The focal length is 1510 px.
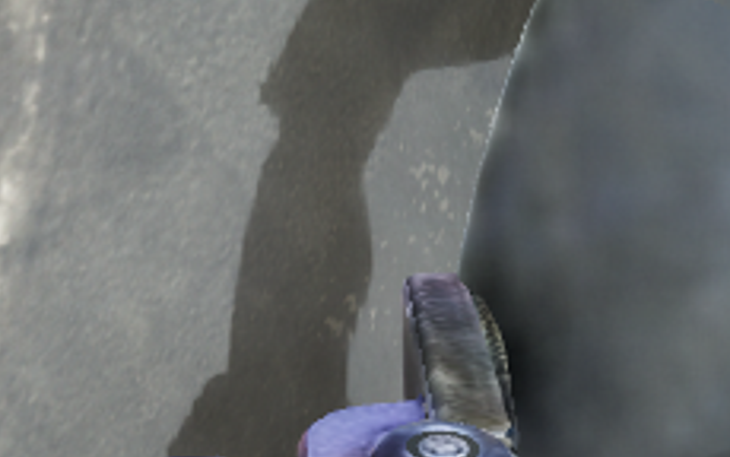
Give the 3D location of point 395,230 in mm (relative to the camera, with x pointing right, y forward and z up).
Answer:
(5, 237, 0)

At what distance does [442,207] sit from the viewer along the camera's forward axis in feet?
0.80

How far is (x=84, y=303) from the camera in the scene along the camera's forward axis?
0.626 feet

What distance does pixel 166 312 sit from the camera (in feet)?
0.66

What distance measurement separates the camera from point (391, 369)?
245mm

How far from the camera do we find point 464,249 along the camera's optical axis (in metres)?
0.16

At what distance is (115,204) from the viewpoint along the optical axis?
19.1cm

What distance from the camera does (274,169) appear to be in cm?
21.2

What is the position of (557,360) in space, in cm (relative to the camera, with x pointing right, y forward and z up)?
(1.9, 15.0, -1.3)

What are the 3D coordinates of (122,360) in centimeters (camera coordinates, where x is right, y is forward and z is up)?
(-3.2, 19.8, -1.7)

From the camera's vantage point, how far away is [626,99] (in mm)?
139

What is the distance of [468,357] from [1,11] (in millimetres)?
68

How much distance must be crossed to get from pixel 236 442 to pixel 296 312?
2.1cm

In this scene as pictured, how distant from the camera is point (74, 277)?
18.9 cm
